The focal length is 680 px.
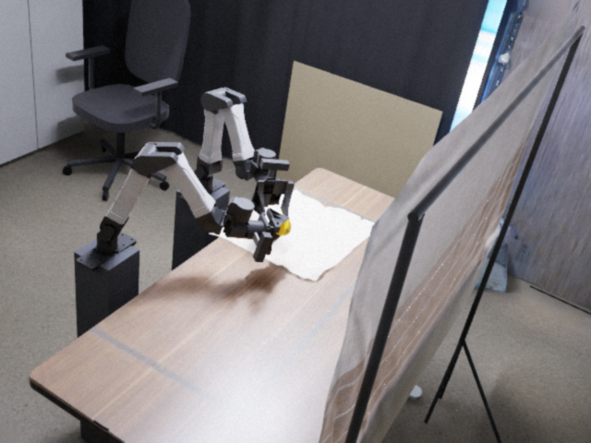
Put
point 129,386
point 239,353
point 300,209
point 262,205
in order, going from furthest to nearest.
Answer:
point 300,209
point 262,205
point 239,353
point 129,386

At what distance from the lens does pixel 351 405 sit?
1369 millimetres

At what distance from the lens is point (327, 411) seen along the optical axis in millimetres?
1185

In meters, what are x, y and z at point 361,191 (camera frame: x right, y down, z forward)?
(0.257, -0.117, 2.641)

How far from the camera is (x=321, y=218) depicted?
2427mm

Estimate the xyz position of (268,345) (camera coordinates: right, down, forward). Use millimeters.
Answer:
(-75, 340, 1849)

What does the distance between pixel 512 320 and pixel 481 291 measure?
99.3cm

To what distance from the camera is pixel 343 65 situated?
3787 mm

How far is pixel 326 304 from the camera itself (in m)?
2.035

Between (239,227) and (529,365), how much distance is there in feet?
6.368

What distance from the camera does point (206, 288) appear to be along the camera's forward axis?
2.012 m

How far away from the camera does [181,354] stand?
177.1cm

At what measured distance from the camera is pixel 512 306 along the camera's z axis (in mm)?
3624

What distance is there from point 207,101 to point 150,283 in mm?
1380

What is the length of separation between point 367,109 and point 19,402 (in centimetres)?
231.7

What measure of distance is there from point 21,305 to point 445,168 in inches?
95.04

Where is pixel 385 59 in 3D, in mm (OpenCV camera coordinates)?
(487, -876, 3665)

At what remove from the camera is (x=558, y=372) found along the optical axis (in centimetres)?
324.3

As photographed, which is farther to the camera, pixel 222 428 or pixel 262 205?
pixel 262 205

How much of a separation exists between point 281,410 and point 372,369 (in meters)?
0.540

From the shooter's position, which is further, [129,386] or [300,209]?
[300,209]

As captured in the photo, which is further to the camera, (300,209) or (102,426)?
(300,209)

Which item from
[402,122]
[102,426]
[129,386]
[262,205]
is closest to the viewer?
[102,426]
